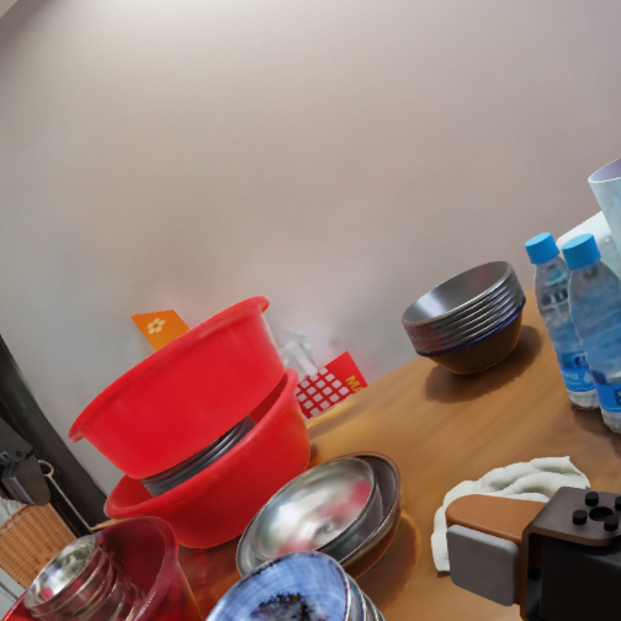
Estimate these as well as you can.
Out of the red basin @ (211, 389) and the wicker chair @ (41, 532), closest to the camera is the red basin.
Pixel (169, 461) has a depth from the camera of 47.4 centimeters.
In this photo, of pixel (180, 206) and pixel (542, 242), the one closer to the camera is pixel (542, 242).
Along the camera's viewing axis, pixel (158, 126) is 109.6 centimeters out.
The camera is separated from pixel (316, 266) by 113.9 centimeters.
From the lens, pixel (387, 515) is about 28.1 centimeters away.
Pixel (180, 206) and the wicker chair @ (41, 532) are 106.0 centimeters apart.
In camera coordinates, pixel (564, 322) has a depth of 31.2 centimeters.
